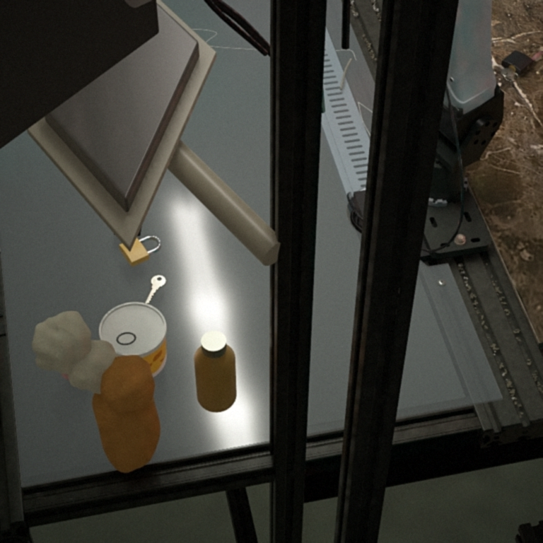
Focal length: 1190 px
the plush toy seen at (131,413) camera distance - 1068 mm
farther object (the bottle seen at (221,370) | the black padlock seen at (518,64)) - the black padlock
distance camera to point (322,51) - 757 mm
